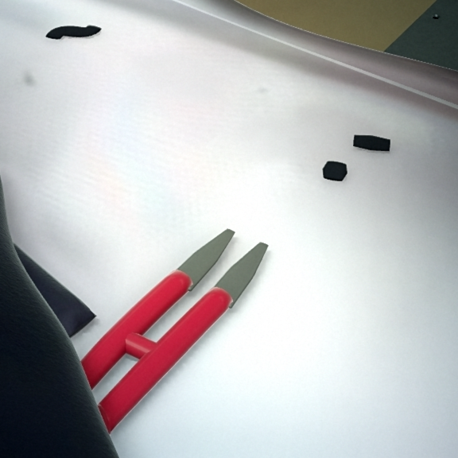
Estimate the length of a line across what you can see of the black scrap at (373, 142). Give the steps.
Physical size ≈ 1.7 cm
Edges: (353, 140), (390, 145)
Size in pixels = √((390 - 353)² + (145 - 140)²) = 37 px
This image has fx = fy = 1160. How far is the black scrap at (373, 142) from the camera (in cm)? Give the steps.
Distance from the camera = focal length × physical size / size in pixels = 1160 × 1.7 / 37 = 53.3 cm
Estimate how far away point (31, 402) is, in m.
0.347
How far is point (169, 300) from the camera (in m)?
0.433
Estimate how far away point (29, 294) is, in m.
0.392
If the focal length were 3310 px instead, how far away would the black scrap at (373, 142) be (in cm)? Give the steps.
Distance from the camera = focal length × physical size / size in pixels = 3310 × 1.7 / 37 = 152.1 cm
